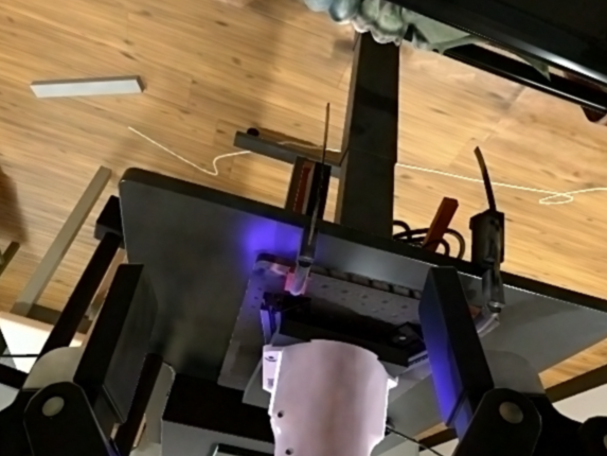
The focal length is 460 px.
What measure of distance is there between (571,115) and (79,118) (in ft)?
5.902

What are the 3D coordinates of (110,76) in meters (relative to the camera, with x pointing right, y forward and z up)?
(-0.697, 1.626, 0.546)

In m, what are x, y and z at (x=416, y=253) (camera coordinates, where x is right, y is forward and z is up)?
(0.124, 0.499, -0.028)

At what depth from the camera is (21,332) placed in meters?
1.578

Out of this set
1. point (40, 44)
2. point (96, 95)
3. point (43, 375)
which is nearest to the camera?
point (43, 375)

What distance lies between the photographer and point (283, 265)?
1.698 ft

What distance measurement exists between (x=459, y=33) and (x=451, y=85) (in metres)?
1.077

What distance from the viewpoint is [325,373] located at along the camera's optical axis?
0.540 m

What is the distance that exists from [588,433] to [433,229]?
0.594 meters

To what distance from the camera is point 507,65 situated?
0.510 m

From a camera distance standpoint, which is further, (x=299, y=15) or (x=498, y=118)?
(x=498, y=118)

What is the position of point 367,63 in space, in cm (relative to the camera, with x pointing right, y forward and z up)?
(11.7, 83.2, 30.2)

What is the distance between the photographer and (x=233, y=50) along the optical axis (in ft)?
4.841

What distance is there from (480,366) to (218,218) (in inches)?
15.80

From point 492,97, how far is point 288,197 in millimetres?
735

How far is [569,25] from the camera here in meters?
0.400

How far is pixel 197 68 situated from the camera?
5.083ft

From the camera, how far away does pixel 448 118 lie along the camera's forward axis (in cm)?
155.7

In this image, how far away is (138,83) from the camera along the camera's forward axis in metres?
1.601

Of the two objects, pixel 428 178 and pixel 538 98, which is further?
pixel 428 178

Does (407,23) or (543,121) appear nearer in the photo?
(407,23)

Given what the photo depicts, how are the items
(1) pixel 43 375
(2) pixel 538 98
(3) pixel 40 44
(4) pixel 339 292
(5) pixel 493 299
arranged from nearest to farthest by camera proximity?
1. (1) pixel 43 375
2. (5) pixel 493 299
3. (4) pixel 339 292
4. (2) pixel 538 98
5. (3) pixel 40 44

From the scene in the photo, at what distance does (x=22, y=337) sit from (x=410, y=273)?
5.283 ft
